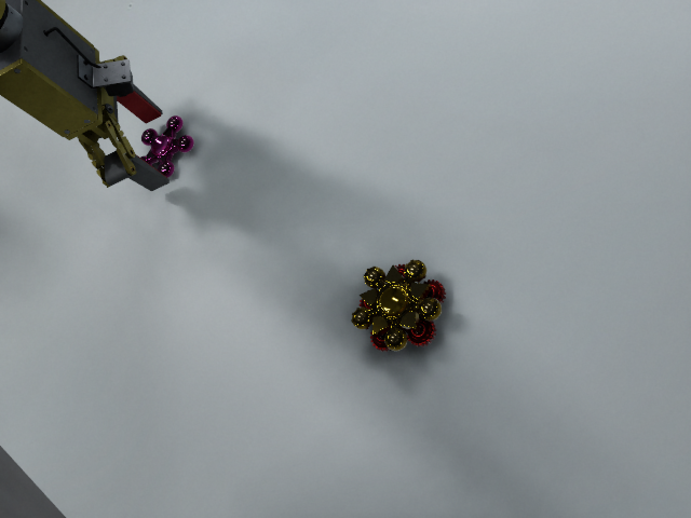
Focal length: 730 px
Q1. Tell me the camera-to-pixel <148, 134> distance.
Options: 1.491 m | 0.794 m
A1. 0.794 m

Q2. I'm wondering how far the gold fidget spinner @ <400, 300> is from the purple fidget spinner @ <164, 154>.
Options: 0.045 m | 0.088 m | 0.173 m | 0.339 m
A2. 0.339 m

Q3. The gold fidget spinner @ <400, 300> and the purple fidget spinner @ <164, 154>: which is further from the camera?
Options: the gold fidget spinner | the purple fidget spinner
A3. the purple fidget spinner

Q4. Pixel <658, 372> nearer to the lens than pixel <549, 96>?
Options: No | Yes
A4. Yes

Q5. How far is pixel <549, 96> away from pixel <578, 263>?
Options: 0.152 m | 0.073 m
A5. 0.152 m

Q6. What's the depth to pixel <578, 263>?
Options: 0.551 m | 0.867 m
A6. 0.551 m

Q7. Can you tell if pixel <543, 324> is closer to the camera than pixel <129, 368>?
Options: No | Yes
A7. Yes

